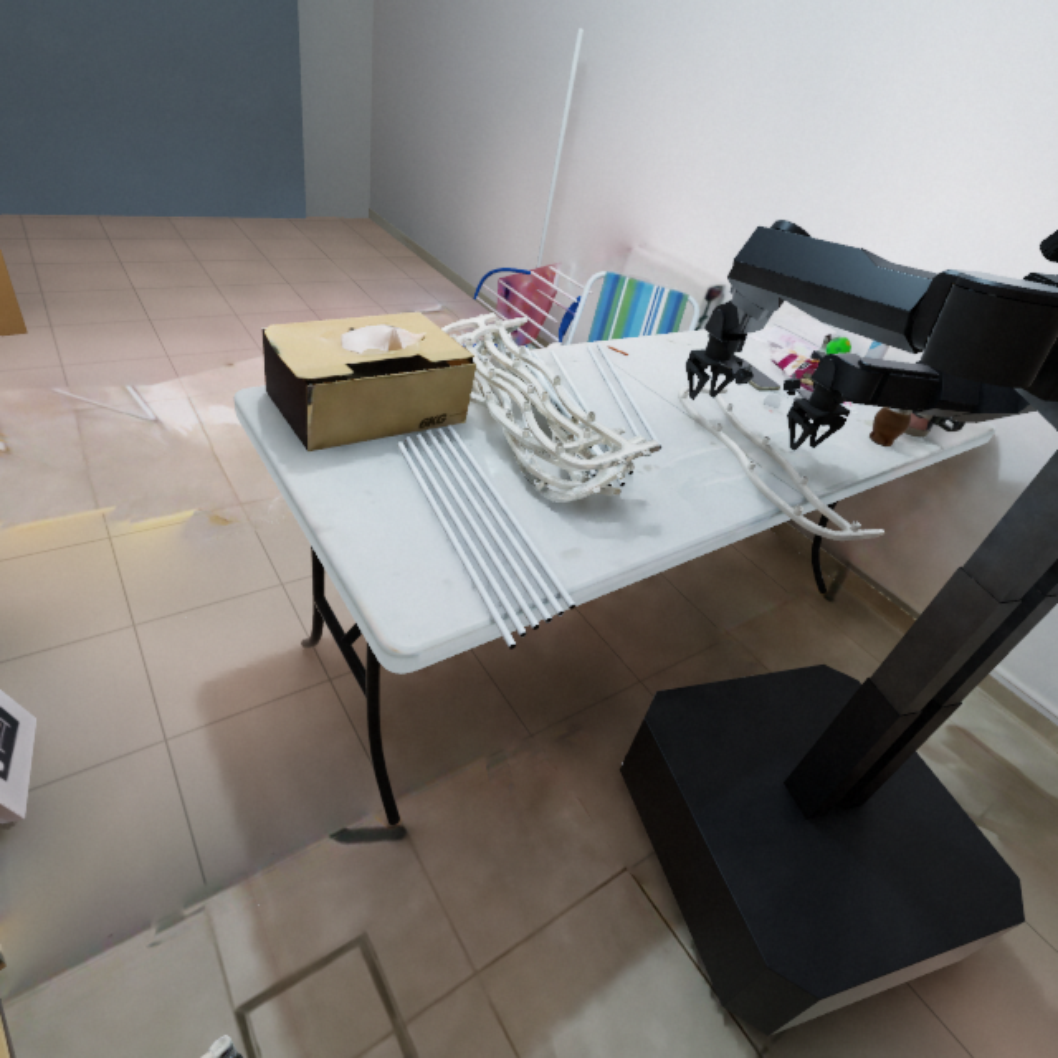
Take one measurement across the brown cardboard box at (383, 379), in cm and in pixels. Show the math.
True size ~ 39.5 cm
Edges: (266, 390), (475, 371)
Size in pixels = sqrt((475 - 266)**2 + (390 - 371)**2) = 210 px
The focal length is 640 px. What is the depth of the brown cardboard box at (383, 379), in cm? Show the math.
Depth = focal length * true size / size in pixels = 640 * 39.5 / 210 = 120.4 cm
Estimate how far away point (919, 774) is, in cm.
141.0
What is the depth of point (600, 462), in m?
1.04
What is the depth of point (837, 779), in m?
1.19
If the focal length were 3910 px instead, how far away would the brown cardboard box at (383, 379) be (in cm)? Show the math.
Depth = focal length * true size / size in pixels = 3910 * 39.5 / 210 = 735.5 cm
